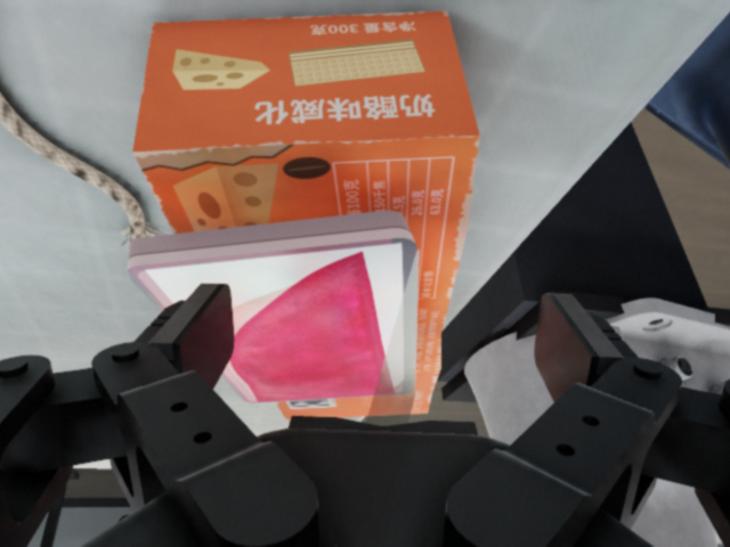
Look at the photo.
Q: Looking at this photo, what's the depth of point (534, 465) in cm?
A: 6.9 cm
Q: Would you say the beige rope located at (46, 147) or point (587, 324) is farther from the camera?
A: the beige rope located at (46, 147)
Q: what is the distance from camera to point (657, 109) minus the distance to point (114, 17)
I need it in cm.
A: 23.2 cm
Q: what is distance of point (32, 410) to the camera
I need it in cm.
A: 9.4 cm
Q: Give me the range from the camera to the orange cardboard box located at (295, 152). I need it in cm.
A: 12.8 cm
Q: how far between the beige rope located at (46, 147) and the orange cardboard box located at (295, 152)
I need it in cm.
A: 11.3 cm
